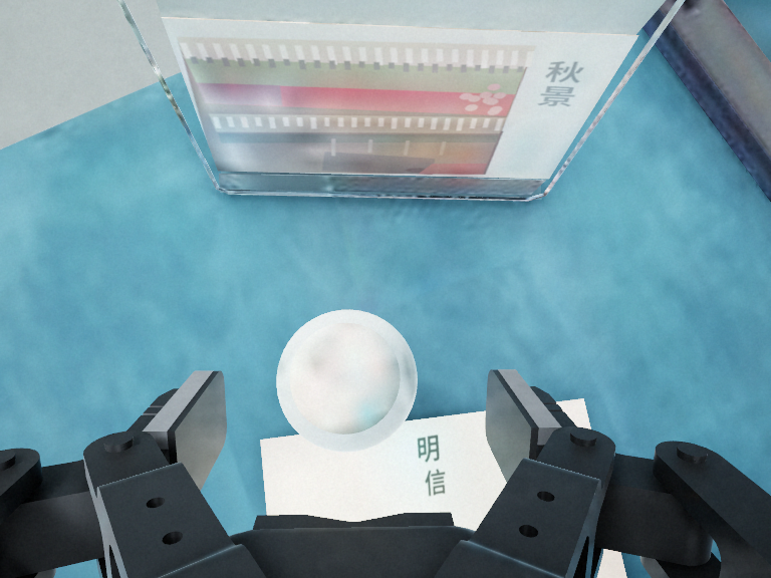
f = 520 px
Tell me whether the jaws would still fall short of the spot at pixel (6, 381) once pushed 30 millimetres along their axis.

Yes.

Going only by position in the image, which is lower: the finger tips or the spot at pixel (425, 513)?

The spot at pixel (425, 513).

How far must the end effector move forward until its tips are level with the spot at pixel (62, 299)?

Roughly 87 millimetres.

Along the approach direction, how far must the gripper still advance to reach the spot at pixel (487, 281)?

Roughly 91 millimetres.

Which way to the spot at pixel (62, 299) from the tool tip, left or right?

Left.

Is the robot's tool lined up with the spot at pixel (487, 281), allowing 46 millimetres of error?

No.

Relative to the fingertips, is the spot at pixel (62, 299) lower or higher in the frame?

Higher.

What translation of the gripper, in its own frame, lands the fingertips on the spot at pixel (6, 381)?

Left 148 millimetres, down 22 millimetres and forward 73 millimetres.

